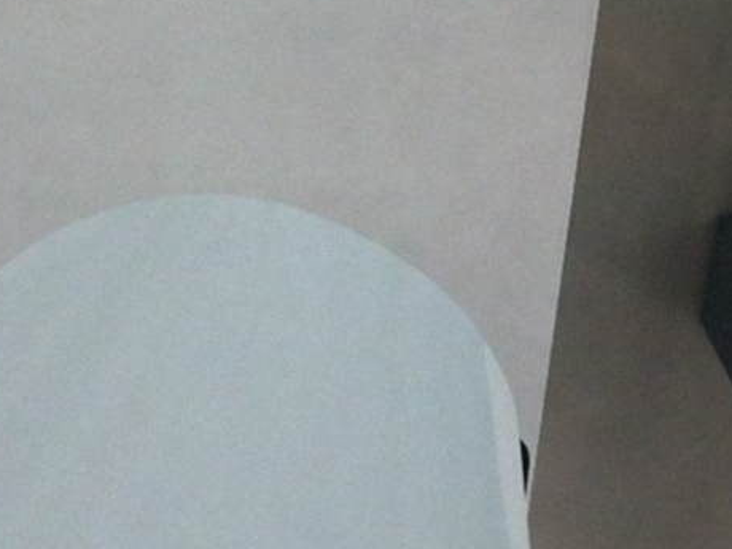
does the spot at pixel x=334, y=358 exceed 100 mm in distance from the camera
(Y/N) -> Y
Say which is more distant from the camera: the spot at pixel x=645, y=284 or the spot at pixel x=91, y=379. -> the spot at pixel x=645, y=284
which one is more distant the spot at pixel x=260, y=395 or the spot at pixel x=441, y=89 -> the spot at pixel x=441, y=89
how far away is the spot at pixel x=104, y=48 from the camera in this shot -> 429 mm
